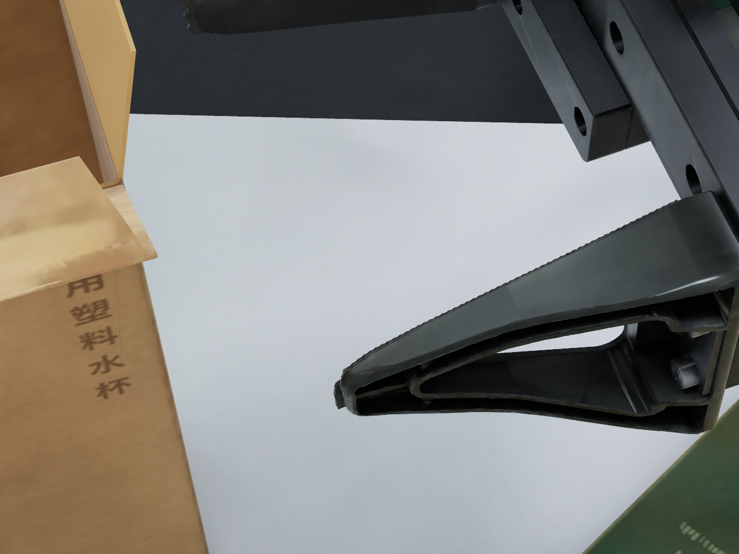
Prompt: Is it the case that the spot at <674, 157> lies farther from the camera than the spot at <60, 513>? Answer in JSON.
Response: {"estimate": false}

Prompt: Along the viewing direction, how far away is the spot at <671, 37> in inches? Roughly is fine. Answer in JSON.
Response: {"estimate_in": 13}

Prompt: Depth estimate for the spot at <653, 381>, please. In inches, please. Roughly is fine. Answer in JSON.
Response: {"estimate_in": 14}

Prompt: Estimate how far from the lens the spot at <484, 400> is. In inches, please. Roughly is fine. Answer in JSON.
Response: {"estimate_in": 14}

Prompt: How far into the scene is the spot at <709, 289>, counting from the camera in inches? Roughly is fine. Answer in JSON.
Response: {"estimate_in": 12}

Prompt: Distance of the spot at <647, 372> from the lens in inches? Roughly is fine. Answer in JSON.
Response: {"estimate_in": 14}

